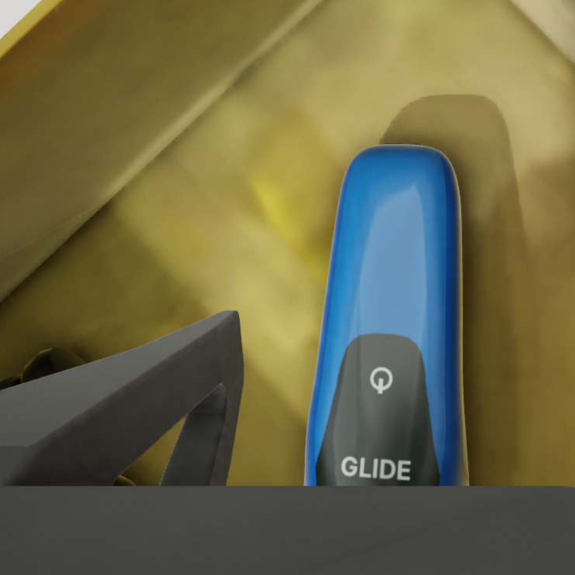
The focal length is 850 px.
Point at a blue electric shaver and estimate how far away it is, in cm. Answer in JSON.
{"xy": [414, 315], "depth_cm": 25.1}
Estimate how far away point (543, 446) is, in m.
0.28
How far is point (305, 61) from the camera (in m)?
0.30
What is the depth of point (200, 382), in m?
0.12
